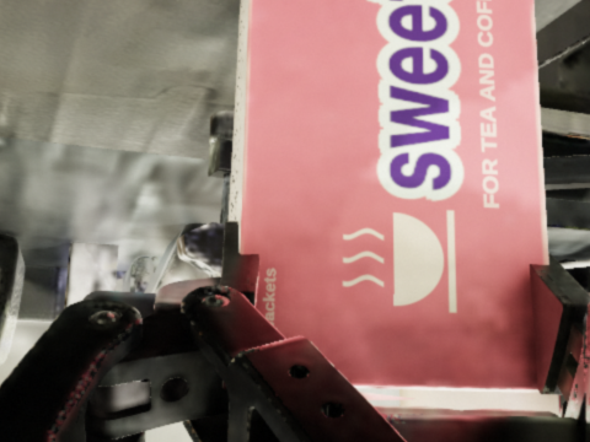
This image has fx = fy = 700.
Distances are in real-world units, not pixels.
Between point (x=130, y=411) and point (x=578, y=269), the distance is 112 cm.
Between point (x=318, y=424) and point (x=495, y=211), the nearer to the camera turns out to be point (x=318, y=424).
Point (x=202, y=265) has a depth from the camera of 42 cm.
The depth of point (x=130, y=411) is 12 cm.
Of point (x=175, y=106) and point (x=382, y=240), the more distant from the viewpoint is point (x=175, y=106).
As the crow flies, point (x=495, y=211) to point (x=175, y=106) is 40 cm.
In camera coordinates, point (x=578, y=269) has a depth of 113 cm.
